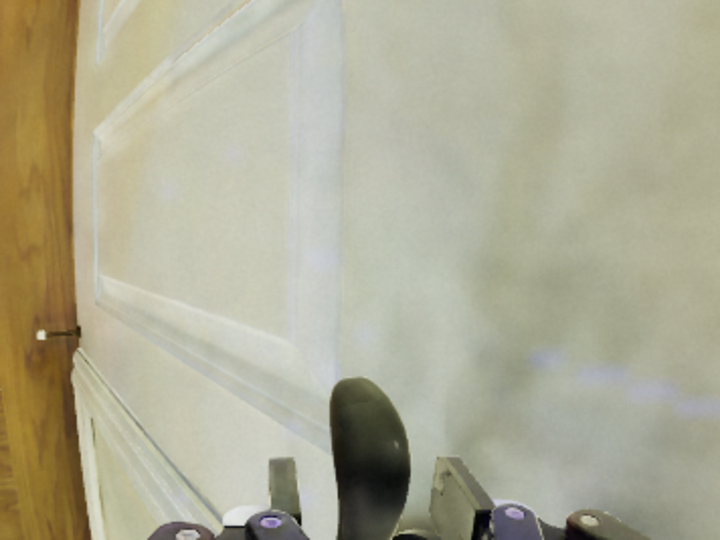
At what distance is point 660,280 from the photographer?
128 mm

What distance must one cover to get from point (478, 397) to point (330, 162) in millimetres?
134

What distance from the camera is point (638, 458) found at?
5.09 inches

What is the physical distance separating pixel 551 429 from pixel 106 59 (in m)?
0.701

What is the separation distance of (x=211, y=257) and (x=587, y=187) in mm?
267

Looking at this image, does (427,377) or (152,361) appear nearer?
(427,377)

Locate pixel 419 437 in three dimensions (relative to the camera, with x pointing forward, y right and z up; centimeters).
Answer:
(19.9, 2.3, -6.2)

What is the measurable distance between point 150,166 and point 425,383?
37.0 centimetres

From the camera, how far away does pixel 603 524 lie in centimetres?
11.3

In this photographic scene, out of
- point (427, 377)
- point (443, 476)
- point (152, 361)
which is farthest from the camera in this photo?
point (152, 361)

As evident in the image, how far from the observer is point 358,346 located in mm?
229

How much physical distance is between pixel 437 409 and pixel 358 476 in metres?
0.062

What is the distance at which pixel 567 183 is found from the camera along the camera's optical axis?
150mm

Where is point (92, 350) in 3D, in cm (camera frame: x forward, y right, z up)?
(78.4, -41.8, -11.7)

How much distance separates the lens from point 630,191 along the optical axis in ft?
0.441

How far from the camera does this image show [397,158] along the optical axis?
0.683 ft

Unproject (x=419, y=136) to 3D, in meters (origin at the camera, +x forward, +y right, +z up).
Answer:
(0.198, 0.022, 0.049)

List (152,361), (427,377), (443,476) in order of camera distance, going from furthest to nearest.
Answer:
1. (152,361)
2. (427,377)
3. (443,476)

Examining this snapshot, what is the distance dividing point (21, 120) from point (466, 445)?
965mm

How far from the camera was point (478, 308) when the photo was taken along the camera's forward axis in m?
0.178

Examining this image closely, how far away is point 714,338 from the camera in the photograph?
115 mm

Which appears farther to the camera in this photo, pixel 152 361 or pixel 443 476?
pixel 152 361
